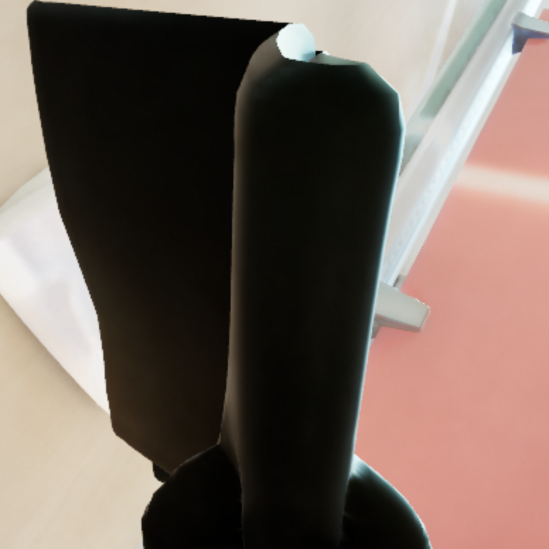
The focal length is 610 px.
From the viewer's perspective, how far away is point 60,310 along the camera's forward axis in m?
0.332

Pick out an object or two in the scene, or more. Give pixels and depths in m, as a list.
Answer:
- folded black towel [197,234]: 0.159 m

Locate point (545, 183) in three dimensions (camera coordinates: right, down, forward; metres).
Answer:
(0.349, -0.118, 0.772)

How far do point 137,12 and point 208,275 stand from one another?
6.7 centimetres

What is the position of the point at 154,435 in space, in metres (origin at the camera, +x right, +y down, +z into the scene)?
(-0.042, 0.056, 0.214)

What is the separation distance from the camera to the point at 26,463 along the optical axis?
1.153 feet

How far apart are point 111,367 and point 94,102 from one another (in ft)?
0.323

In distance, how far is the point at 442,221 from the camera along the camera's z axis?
29.69 inches

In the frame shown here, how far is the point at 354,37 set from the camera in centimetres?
60.1

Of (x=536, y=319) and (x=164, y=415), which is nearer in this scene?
(x=164, y=415)

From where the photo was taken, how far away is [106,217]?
0.588ft

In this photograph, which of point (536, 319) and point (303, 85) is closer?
point (303, 85)

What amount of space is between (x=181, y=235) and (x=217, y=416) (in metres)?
0.060

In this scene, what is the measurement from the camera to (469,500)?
0.511 m

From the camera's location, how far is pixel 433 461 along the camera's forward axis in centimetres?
54.0

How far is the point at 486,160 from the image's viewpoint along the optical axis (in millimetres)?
823

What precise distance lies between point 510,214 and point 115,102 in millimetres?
672

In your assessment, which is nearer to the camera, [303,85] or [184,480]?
[303,85]
